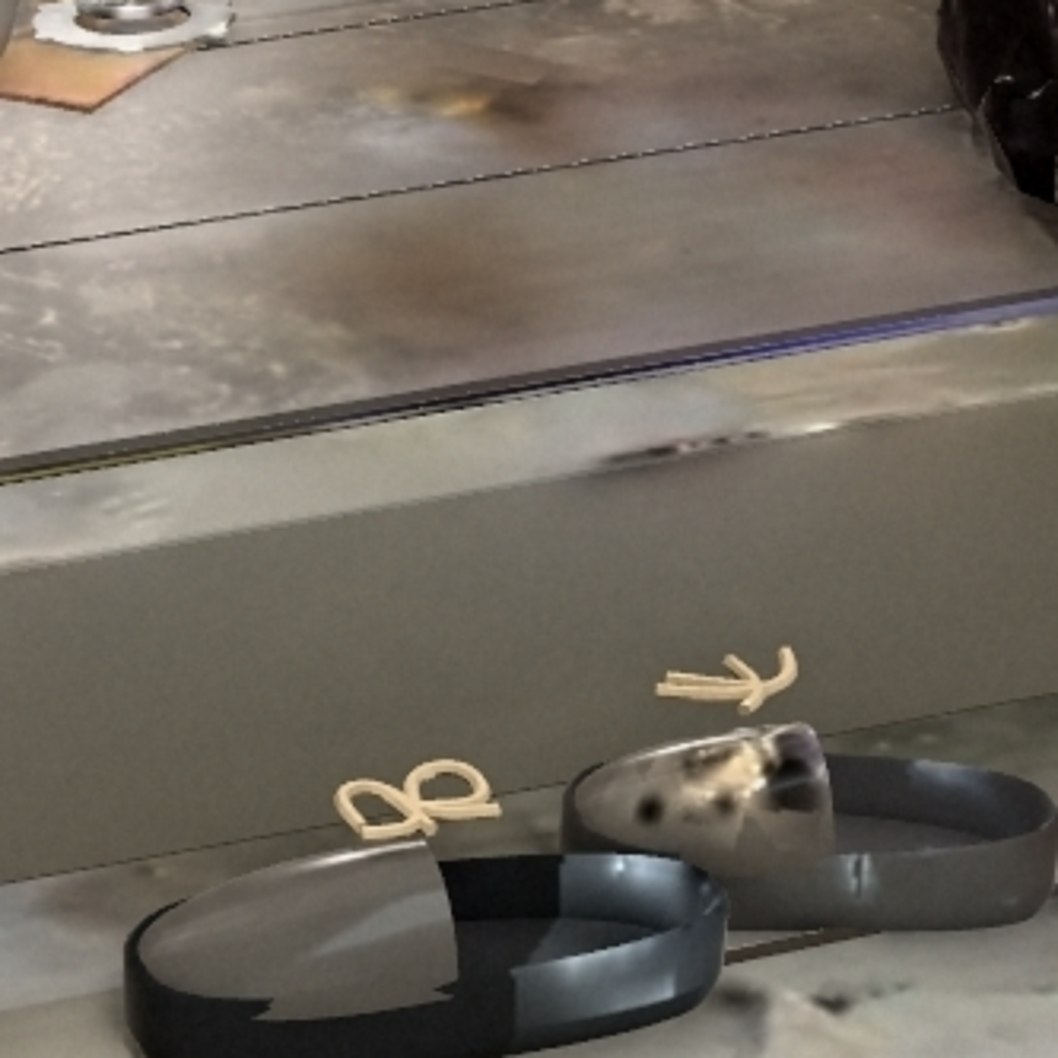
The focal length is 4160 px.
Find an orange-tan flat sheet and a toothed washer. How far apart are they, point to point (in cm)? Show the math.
Orange-tan flat sheet: pixel (55, 68), depth ≈ 221.7 cm
Toothed washer: pixel (52, 27), depth ≈ 224.8 cm
Gap in the image plane ≈ 2.5 cm
Depth gap = 224.8 − 221.7 = 3.1 cm
Straight-line distance = √(gap in the image plane² + depth gap²) = √(2.5² + 3.1²) = 4.0 cm
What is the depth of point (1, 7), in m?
2.203
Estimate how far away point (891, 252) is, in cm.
203.3
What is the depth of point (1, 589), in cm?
181.2
